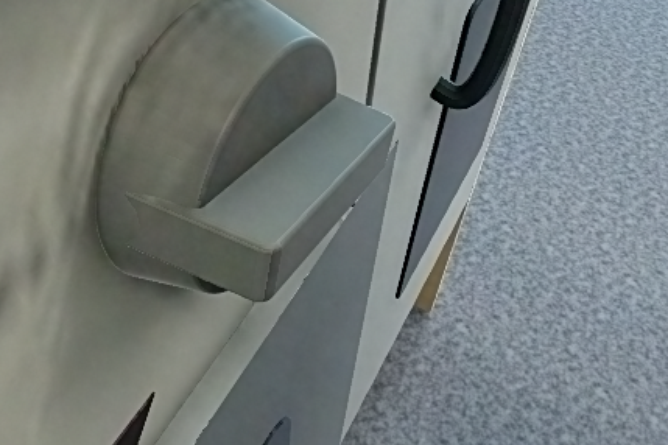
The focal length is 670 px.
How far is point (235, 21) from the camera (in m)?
0.081
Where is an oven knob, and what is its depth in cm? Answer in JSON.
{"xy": [217, 105], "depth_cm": 7.5}
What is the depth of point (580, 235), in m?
0.848
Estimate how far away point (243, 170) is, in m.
0.083
